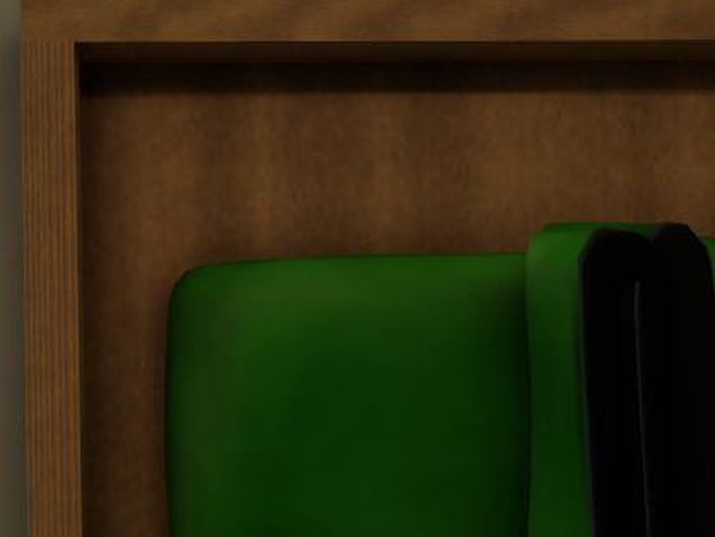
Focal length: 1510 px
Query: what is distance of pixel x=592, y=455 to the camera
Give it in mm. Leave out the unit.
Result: 206
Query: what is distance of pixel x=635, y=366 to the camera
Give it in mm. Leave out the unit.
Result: 199
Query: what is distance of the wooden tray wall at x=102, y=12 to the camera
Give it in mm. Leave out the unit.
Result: 227
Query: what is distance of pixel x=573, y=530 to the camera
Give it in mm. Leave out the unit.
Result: 213
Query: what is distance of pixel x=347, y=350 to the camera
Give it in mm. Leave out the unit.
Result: 237
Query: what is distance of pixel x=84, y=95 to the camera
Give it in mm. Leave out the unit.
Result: 243
